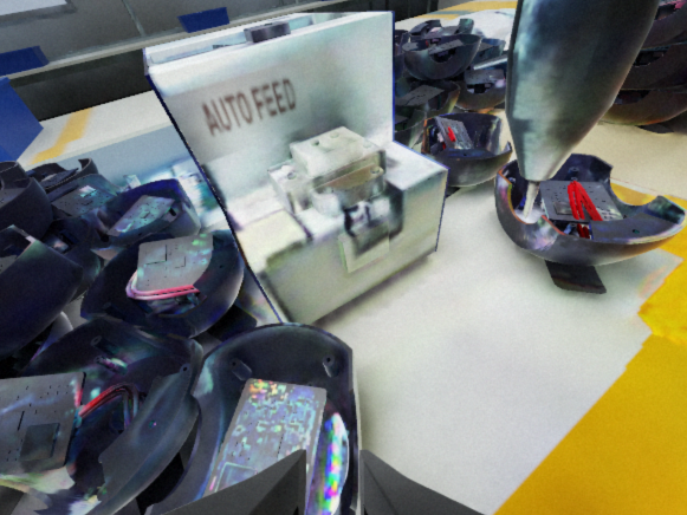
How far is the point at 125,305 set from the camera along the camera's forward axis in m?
0.20

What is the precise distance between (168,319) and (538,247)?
0.24m

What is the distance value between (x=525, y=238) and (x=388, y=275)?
100mm

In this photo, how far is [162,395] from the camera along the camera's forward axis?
0.13m

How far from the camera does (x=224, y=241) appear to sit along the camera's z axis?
21.2cm

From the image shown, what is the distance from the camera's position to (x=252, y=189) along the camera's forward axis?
0.504 ft

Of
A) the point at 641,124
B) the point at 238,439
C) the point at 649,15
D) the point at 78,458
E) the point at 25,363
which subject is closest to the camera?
the point at 649,15

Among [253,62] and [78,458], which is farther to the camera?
[78,458]

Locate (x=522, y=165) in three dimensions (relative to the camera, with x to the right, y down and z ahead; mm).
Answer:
(72, -37, 107)

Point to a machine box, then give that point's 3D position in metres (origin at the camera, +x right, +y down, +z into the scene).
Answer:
(309, 135), at (-0.020, -0.071, 0.151)

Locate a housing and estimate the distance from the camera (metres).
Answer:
(462, 47), 0.335 metres

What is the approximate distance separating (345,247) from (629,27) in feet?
0.38

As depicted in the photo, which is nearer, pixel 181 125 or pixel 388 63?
pixel 181 125

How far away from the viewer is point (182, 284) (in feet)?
0.61

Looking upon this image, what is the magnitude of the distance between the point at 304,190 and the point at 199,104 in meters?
0.06

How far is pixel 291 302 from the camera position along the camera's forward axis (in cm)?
15.2

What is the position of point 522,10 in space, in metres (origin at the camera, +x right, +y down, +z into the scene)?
(0.054, -0.076, 0.079)

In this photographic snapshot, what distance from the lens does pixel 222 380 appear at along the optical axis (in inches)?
5.73

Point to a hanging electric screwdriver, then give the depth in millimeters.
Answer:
(553, 75), 79 millimeters

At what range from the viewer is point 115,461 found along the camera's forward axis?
11.1 cm
